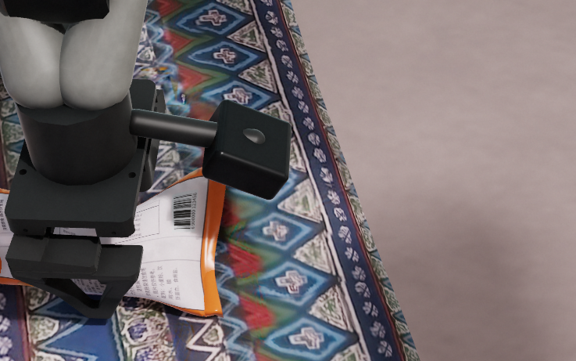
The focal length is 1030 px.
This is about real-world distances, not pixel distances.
distance the spot at [150, 169] and the spot at [45, 254]
approx. 72 millimetres
In this picture, how far from the camera is the spot at [109, 256]?
approx. 534 millimetres
Check: the spot at [30, 273] nearer than 300 millimetres to camera?
no
